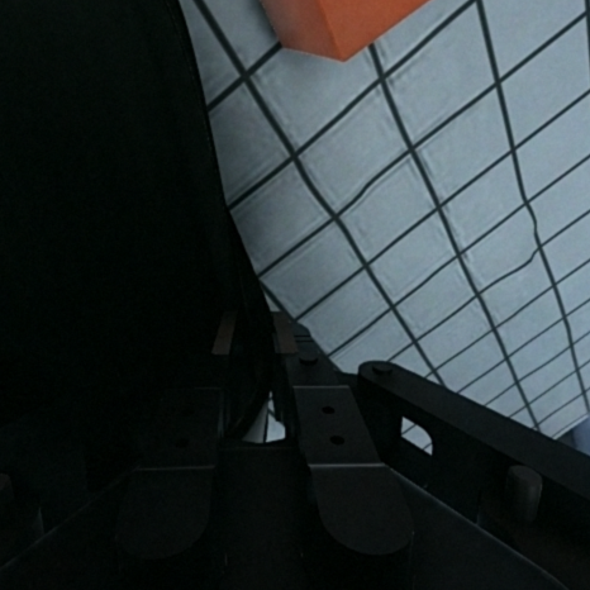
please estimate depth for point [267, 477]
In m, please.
Approx. 0.08 metres.
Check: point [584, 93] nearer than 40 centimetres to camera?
Yes.
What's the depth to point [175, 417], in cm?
Approx. 8 centimetres.
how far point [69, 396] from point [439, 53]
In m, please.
Approx. 0.18 metres.
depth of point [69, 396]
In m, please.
Approx. 0.09 metres.
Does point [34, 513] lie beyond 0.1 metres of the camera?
No.
